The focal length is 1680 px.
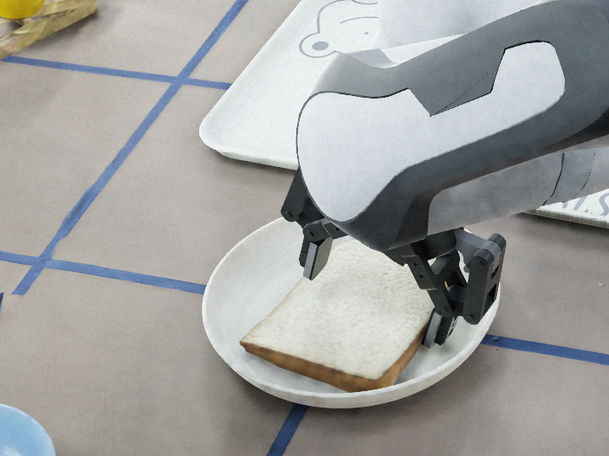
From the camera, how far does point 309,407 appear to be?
1079 millimetres

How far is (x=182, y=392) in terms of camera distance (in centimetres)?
110.3

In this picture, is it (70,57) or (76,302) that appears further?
(70,57)

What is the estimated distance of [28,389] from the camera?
3.684 ft

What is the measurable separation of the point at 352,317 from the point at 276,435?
10.1 cm

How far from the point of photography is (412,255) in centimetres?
103.9

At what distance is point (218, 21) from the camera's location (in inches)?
57.68

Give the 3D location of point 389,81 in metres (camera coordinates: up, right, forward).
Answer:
(0.068, 0.039, 0.777)

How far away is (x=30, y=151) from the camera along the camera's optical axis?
4.401 feet

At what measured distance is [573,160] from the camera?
837mm

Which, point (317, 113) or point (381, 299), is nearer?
point (317, 113)

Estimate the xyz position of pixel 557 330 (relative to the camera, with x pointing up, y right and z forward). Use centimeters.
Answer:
(-6.8, 16.7, 110.7)

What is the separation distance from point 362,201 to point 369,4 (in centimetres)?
66.7

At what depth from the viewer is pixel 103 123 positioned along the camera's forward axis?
53.60 inches

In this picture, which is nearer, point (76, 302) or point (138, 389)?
point (138, 389)

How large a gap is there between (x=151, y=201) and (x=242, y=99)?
13.4 cm

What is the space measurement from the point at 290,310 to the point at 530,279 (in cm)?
16.7

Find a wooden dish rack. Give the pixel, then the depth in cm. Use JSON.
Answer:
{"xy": [57, 18], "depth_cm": 147.7}
